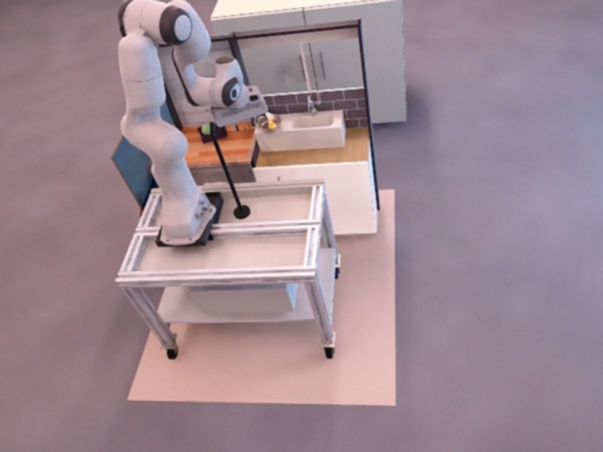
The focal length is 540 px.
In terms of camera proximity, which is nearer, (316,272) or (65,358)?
(316,272)

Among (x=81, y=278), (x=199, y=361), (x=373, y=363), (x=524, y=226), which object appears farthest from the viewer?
(x=81, y=278)

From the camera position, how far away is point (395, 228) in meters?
2.372

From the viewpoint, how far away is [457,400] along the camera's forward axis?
71.33 inches

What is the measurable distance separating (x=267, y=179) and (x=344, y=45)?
0.815m

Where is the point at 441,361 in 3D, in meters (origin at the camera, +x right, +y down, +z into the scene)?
(0.504, 0.487, 1.917)

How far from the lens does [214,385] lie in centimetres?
201.9

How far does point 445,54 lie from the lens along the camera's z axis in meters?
3.216

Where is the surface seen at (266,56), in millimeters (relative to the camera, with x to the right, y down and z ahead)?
(-169, -815, 2599)

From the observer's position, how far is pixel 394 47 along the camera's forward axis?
2485 millimetres

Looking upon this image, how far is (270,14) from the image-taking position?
7.987 feet

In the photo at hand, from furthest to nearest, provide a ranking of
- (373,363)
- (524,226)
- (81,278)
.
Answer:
1. (81,278)
2. (524,226)
3. (373,363)

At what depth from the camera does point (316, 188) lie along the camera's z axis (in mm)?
1898

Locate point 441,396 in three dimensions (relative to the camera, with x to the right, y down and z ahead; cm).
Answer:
(48.1, 58.8, 183.1)

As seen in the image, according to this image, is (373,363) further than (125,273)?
Yes

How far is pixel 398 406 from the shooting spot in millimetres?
1837

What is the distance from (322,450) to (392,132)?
65.49 inches

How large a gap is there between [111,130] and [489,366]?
99.77 inches

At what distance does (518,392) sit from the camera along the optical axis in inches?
70.55

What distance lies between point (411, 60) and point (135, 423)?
247.7cm

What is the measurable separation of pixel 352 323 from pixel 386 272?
27.5cm

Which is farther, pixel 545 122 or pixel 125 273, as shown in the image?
pixel 545 122

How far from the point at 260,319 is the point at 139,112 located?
829mm
